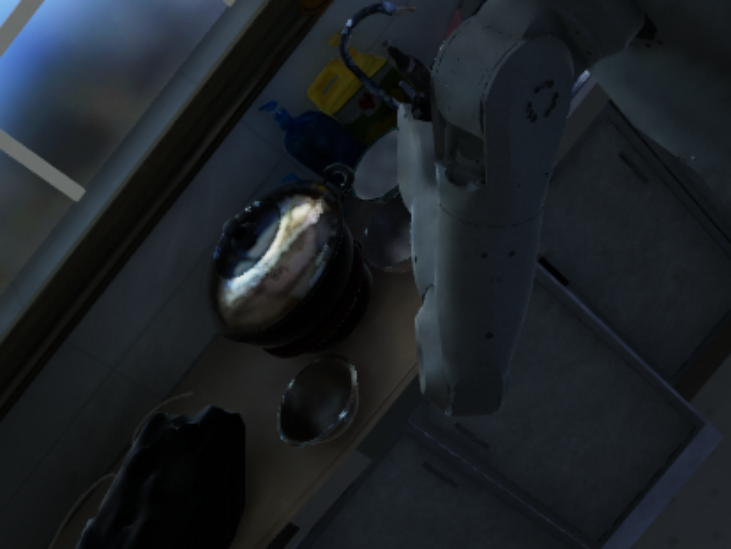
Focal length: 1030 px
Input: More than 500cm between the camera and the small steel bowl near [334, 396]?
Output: no
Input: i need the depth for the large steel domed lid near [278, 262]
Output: approximately 183cm
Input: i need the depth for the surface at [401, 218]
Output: approximately 203cm
